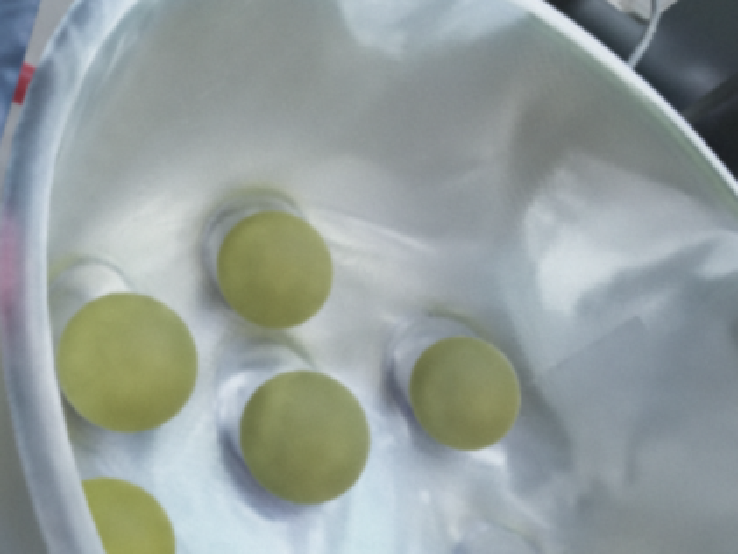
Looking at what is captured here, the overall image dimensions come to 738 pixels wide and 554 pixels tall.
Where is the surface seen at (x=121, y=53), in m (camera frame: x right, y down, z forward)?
(-0.049, -0.045, 0.244)

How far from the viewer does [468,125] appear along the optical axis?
35.3 cm

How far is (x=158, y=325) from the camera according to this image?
0.286 meters

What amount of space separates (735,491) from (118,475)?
17.4cm

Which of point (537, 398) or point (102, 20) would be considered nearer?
point (102, 20)

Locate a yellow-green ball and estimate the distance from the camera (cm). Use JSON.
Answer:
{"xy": [125, 370], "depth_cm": 27.9}

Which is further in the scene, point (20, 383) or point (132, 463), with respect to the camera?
point (132, 463)

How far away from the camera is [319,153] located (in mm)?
351

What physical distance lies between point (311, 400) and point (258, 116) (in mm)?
77

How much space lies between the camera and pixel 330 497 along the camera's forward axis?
31.8 cm

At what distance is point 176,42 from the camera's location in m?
0.271

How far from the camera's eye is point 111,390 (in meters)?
0.279

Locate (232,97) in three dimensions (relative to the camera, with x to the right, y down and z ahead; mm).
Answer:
(-35, -46, 312)

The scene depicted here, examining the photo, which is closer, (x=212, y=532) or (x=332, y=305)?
(x=212, y=532)

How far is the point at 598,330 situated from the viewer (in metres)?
0.376

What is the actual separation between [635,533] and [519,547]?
0.035 m

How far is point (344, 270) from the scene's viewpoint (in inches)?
14.91

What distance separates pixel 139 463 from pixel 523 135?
0.143 meters
